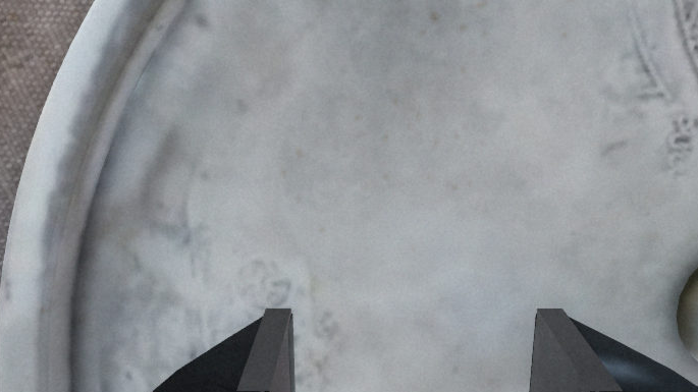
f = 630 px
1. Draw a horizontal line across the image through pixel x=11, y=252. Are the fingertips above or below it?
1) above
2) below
2
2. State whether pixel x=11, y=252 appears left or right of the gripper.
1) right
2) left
2
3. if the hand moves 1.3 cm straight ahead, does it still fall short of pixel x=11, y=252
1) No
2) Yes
2
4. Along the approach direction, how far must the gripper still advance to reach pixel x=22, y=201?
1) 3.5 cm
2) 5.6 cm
1
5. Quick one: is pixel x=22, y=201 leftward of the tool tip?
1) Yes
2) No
1
